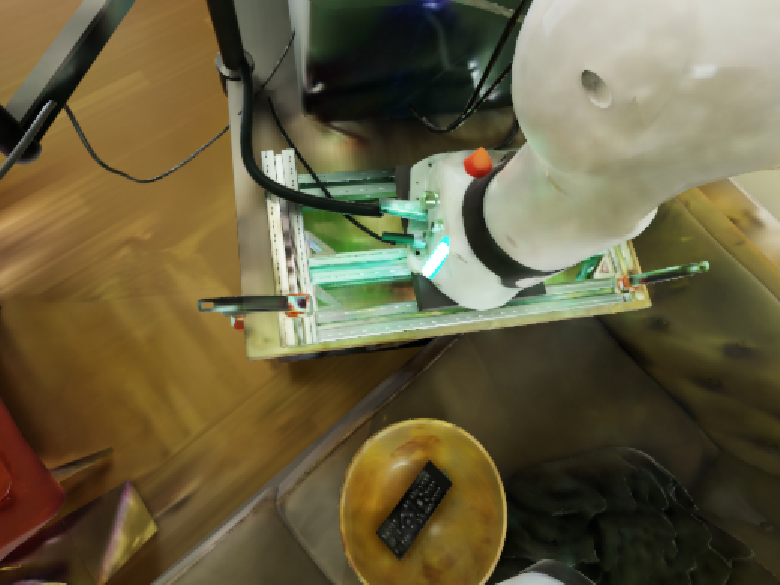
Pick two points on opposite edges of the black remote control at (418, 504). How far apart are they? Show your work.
Actual size ≈ 16.7 cm
Edge pixels: (388, 547), (444, 468)
Size in pixels = √((444 − 388)² + (547 − 468)²) = 97 px
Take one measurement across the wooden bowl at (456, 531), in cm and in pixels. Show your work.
Actual size ≈ 27.9 cm
Edge pixels: (339, 516), (507, 516)
Size in pixels = 507 − 339 = 168 px
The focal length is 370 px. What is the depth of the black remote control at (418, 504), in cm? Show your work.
Depth = focal length × actual size / size in pixels = 370 × 16.7 / 97 = 63.7 cm
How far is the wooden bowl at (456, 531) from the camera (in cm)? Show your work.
Depth = focal length × actual size / size in pixels = 370 × 27.9 / 168 = 61.4 cm
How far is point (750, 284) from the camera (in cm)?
64.6
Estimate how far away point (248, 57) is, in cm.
58.7
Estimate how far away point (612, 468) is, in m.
0.714
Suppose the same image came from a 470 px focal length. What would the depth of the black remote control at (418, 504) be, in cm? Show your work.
Depth = focal length × actual size / size in pixels = 470 × 16.7 / 97 = 80.9 cm
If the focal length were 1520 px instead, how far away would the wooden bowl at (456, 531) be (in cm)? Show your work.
Depth = focal length × actual size / size in pixels = 1520 × 27.9 / 168 = 252.4 cm
